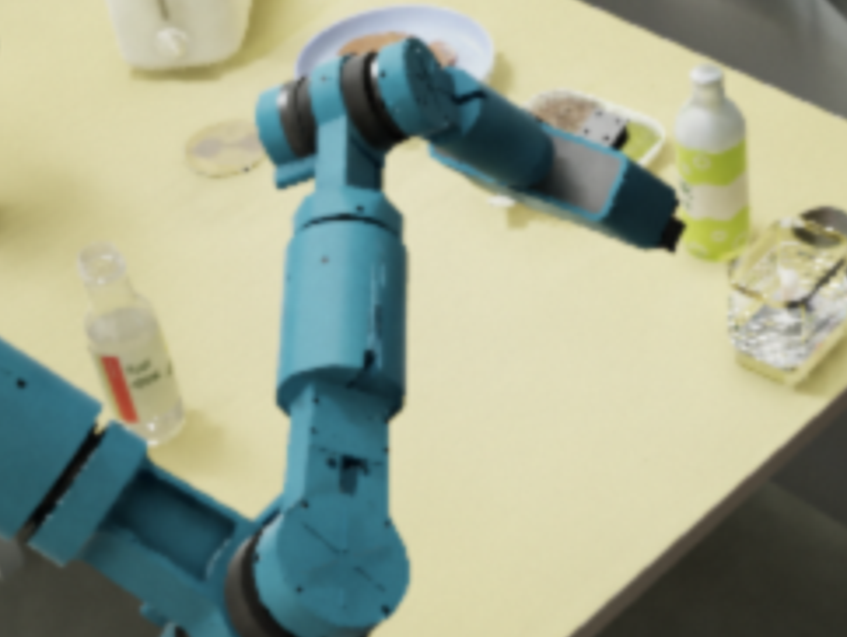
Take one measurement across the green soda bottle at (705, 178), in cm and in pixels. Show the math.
Actual size ≈ 6.2 cm
Edges: (679, 180), (748, 177)
Size in the image = sqrt((748 - 679)^2 + (180 - 177)^2) = 69 px
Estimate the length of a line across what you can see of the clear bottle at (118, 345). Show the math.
Actual size ≈ 5.8 cm
Edges: (91, 355), (160, 332)
Size in the image = sqrt((160 - 91)^2 + (355 - 332)^2) = 73 px
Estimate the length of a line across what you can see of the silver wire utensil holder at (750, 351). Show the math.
Actual size ≈ 14.6 cm
Edges: (791, 217), (791, 384)
Size in the image = 384 - 217 = 167 px
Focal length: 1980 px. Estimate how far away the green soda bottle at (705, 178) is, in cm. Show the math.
Depth = focal length * actual size / size in the image = 1980 * 6.2 / 69 = 177.9 cm
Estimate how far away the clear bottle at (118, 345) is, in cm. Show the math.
Depth = focal length * actual size / size in the image = 1980 * 5.8 / 73 = 157.3 cm
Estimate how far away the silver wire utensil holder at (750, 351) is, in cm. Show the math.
Depth = focal length * actual size / size in the image = 1980 * 14.6 / 167 = 173.1 cm
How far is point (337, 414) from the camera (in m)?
1.020
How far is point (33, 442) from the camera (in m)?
0.953
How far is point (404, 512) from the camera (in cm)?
162.5
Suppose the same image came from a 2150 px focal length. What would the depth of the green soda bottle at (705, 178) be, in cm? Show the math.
Depth = focal length * actual size / size in the image = 2150 * 6.2 / 69 = 193.2 cm
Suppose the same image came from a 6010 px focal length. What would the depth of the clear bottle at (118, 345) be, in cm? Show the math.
Depth = focal length * actual size / size in the image = 6010 * 5.8 / 73 = 477.5 cm
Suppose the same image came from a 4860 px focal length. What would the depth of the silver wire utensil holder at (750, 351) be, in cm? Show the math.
Depth = focal length * actual size / size in the image = 4860 * 14.6 / 167 = 424.9 cm
